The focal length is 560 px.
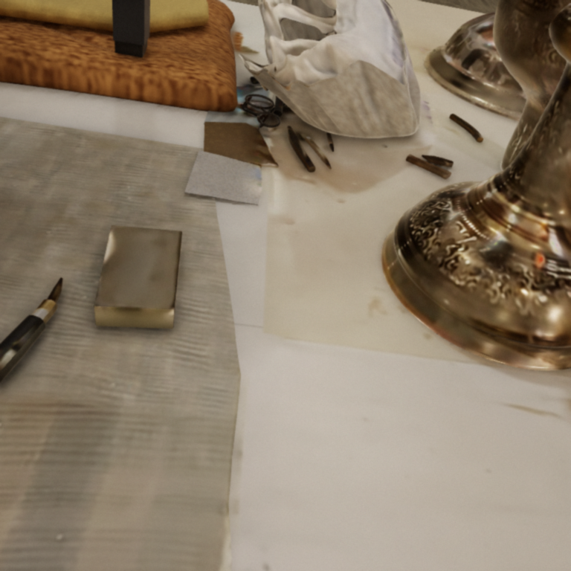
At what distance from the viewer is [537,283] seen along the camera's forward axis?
49.8 centimetres

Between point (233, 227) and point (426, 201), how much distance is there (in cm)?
20.6

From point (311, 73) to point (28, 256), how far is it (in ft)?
1.317

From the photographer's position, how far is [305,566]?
349mm

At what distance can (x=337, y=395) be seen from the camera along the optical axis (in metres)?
0.455

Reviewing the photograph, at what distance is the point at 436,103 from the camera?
98.9 cm

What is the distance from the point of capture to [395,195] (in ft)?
2.358

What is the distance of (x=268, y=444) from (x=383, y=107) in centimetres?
53.6

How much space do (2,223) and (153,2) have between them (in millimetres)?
524

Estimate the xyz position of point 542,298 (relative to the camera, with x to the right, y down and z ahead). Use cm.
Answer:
(22.7, 1.1, 49.6)

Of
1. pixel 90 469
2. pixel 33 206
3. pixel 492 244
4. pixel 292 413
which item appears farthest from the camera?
pixel 33 206

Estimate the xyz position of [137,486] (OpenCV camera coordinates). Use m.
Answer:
(-0.096, 0.131, 0.366)

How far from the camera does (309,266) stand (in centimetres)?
57.6

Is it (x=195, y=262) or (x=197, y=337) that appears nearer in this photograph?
(x=197, y=337)

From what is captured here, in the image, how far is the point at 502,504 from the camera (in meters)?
0.406

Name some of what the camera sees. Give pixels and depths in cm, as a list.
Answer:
- flat grey square (238, 178): 67.6 cm
- white bag (358, 79): 70.7 cm
- grey brown rectangular block (122, 299): 45.7 cm
- eyeglasses (266, 121): 77.9 cm

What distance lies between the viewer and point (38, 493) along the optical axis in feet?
1.154

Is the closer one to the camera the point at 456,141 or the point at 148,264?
the point at 148,264
